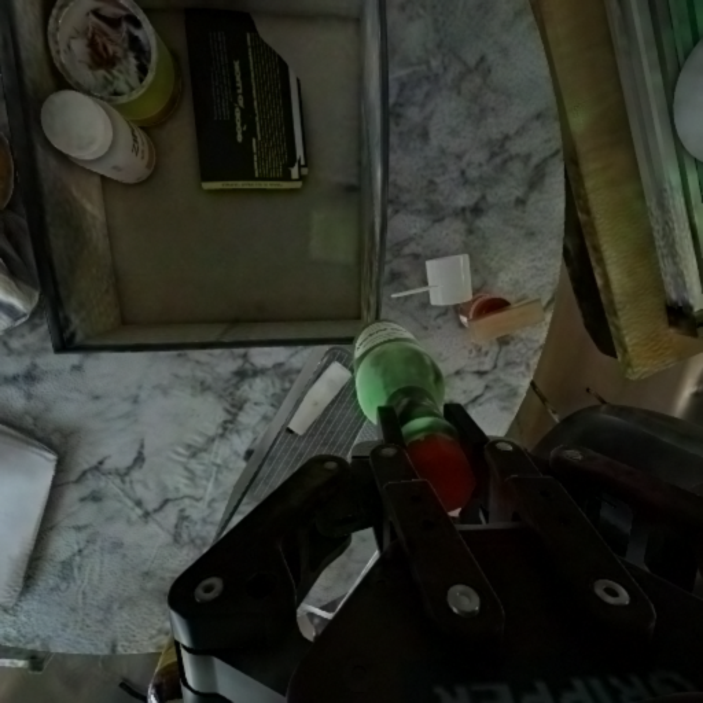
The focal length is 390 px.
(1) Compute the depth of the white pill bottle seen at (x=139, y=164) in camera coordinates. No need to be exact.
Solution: 0.36 m
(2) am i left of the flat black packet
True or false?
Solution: false
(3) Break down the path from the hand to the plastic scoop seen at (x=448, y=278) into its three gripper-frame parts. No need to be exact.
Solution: right 0.08 m; up 0.04 m; forward 0.26 m
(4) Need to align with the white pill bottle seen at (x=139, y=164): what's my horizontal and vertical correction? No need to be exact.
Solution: left 0.22 m; up 0.15 m
